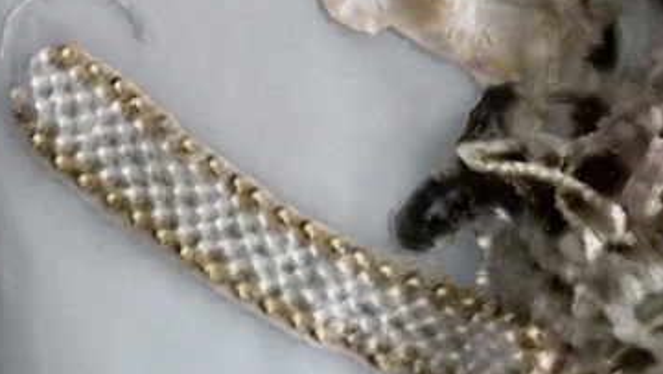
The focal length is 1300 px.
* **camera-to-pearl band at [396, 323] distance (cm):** 28
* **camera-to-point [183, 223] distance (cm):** 27
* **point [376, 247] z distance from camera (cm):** 28
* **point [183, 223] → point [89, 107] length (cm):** 3
